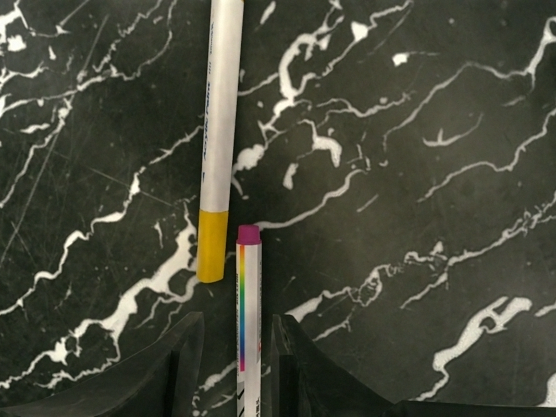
how far away is the white pen seen at (251, 256) from the yellow pen cap seen at (207, 255)
In centimetres, please.
Answer:
1.9
If I'm looking through this camera, how far away is the yellow pen cap seen at (207, 255) in centimetres?
Answer:
15.8
Let me check the distance from the spot at pixel (429, 112) to the spot at pixel (160, 395). In centimetres, please.
Answer:
14.8
